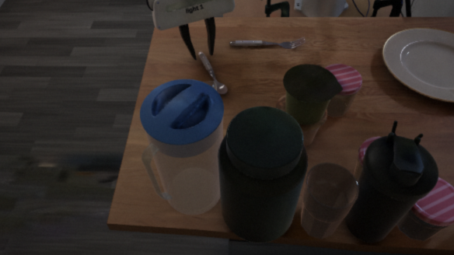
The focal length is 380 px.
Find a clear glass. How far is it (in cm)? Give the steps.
Pixel: (340, 190)
Opposite edges: (302, 196), (352, 206)
Apparent span = √((352 - 302)² + (206 - 196)²) = 51 px
Real span ≈ 7.6 cm
Distance from the camera = focal length × real span / apparent span = 380 × 7.6 / 51 = 56.6 cm
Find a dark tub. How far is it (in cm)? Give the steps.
Pixel: (264, 204)
Opposite edges: (220, 186), (299, 195)
Apparent span = √((299 - 220)² + (195 - 186)²) = 80 px
Real span ≈ 11.8 cm
Distance from the camera = focal length × real span / apparent span = 380 × 11.8 / 80 = 56.0 cm
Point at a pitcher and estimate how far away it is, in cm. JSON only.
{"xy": [190, 162], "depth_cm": 55.2}
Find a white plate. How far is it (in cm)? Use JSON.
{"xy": [441, 63], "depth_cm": 92.1}
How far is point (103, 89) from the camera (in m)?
2.184
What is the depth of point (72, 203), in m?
1.709
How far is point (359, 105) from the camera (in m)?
0.854
